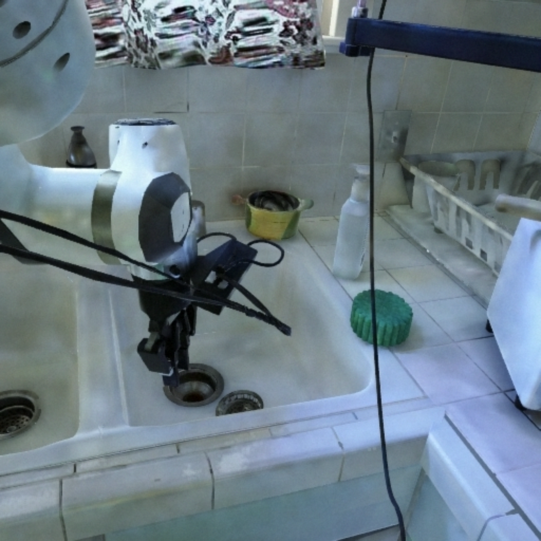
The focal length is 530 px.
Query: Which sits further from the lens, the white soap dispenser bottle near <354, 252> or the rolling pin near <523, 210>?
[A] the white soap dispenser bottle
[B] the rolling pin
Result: A
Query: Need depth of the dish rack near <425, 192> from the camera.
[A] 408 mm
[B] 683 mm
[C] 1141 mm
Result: C
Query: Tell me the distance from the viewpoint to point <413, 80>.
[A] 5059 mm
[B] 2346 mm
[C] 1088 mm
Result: C
